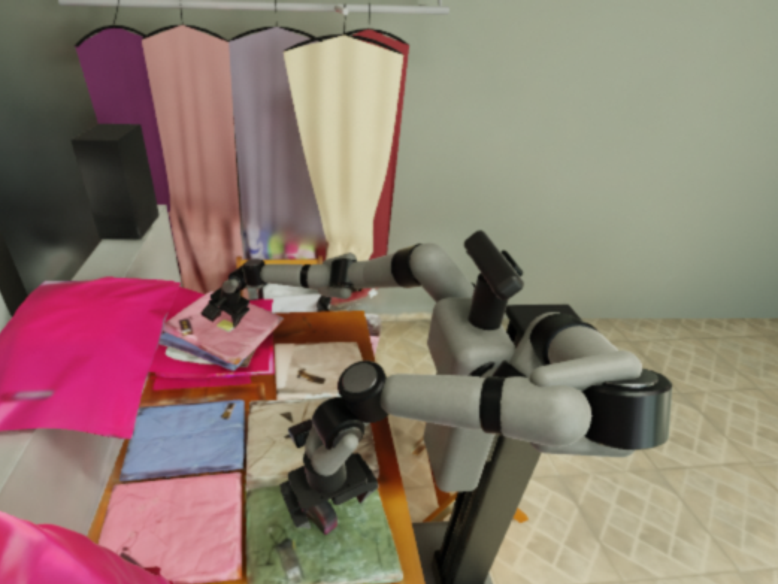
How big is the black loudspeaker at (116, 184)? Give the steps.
True size: about 33.1 cm
Edge pixels: (104, 124), (128, 238)
Size in pixels = sqrt((128 - 104)^2 + (238 - 124)^2) = 116 px
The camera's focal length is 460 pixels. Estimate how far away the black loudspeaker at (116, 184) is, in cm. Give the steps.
Distance = focal length * true size / size in pixels = 460 * 33.1 / 116 = 131.3 cm
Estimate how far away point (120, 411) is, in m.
0.845
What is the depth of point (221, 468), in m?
1.105
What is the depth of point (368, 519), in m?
0.999
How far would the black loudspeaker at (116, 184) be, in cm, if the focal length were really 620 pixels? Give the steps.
Distance = focal length * true size / size in pixels = 620 * 33.1 / 116 = 176.9 cm
